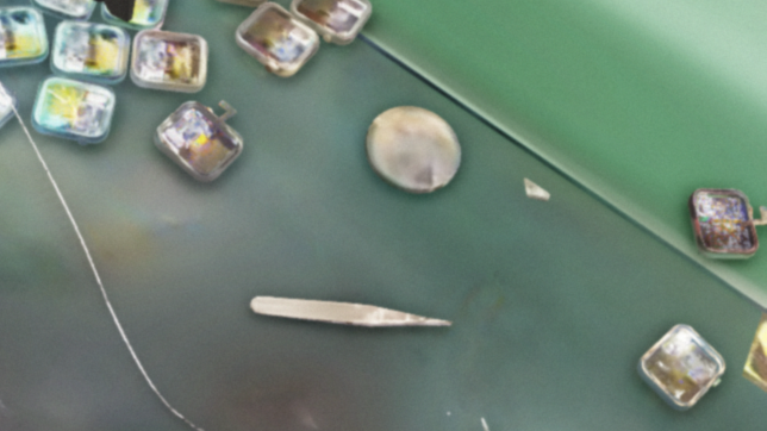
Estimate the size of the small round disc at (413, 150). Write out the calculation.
True span ≈ 5.6 cm
Edges: (369, 128), (455, 171)
Span in pixels = sqrt((455 - 369)^2 + (171 - 128)^2) = 96 px
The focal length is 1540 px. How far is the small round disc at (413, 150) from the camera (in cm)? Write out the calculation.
Depth = focal length * true span / span in pixels = 1540 * 5.6 / 96 = 89.8 cm
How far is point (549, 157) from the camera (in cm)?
91.6
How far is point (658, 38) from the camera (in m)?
0.97
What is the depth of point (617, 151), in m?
0.93
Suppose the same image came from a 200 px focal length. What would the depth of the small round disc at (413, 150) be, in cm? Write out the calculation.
Depth = focal length * true span / span in pixels = 200 * 5.6 / 96 = 11.7 cm
